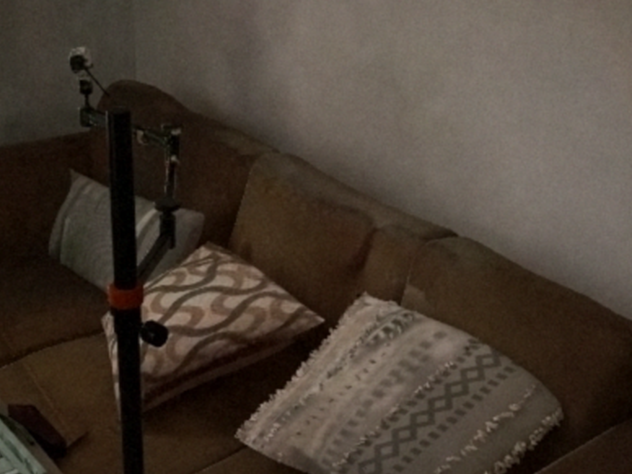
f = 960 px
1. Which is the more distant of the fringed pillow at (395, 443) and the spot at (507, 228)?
The spot at (507, 228) sits farther back.
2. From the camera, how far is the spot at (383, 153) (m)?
It's about 2.81m away.
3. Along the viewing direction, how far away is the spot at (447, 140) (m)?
I'd say 2.62m.
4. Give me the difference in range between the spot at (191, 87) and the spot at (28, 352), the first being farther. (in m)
Roughly 0.95m farther from the camera.
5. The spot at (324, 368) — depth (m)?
2.13m.
